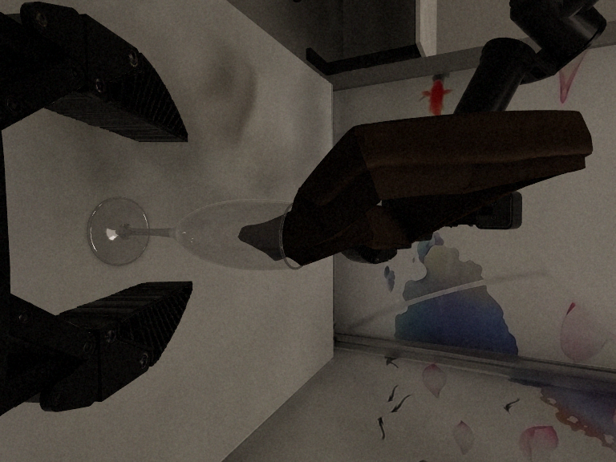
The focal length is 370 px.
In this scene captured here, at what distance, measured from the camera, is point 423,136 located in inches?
7.82

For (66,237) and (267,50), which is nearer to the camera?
(66,237)

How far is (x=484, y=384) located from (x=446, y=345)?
0.14m

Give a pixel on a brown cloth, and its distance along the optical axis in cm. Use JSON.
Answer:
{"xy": [356, 168], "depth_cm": 19.3}

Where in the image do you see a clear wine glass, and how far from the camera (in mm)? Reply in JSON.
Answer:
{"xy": [208, 228], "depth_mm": 298}

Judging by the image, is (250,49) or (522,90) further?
(522,90)

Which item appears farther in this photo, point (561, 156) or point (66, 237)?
point (66, 237)

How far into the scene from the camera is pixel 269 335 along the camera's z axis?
659 mm

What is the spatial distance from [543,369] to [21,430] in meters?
0.91

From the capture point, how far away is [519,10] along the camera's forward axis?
0.54 metres

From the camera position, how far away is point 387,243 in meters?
0.35

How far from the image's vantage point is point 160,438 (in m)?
0.44

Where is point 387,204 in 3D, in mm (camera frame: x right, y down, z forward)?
(111, -36, 507)

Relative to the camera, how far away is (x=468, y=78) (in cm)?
86.2

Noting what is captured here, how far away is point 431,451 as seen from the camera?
1.929 feet

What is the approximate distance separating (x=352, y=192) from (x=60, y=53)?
14.5 cm

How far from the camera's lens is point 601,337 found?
2.548 feet

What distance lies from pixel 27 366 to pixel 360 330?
0.97m

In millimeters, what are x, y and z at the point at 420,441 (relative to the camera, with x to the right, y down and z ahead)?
(189, 353, 613)
